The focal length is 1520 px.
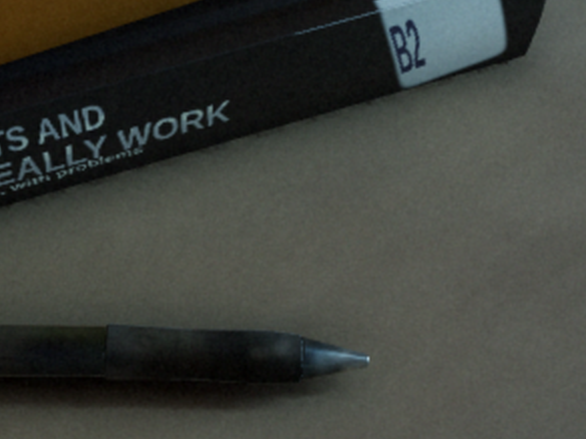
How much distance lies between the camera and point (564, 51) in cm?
34.4

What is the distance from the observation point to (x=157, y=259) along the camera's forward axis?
305 mm

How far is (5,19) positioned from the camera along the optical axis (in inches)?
11.01

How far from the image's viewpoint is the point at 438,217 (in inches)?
12.45

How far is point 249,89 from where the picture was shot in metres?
0.308

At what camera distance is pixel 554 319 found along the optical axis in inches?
11.97

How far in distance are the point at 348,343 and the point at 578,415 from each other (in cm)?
4.6

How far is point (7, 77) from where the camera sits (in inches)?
11.45

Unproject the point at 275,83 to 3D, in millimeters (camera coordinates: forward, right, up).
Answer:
(310, -3, 28)

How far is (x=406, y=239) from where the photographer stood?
1.025 ft

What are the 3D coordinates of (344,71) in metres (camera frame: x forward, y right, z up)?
(0.316, 0.011, 0.031)

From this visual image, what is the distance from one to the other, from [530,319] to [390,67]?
6.2 cm

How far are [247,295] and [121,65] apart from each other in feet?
0.171

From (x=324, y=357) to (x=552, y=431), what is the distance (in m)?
0.046

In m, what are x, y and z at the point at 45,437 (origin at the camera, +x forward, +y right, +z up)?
(0.282, -0.046, -0.041)

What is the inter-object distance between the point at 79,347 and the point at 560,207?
0.350 ft

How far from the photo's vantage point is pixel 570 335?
30.2 centimetres
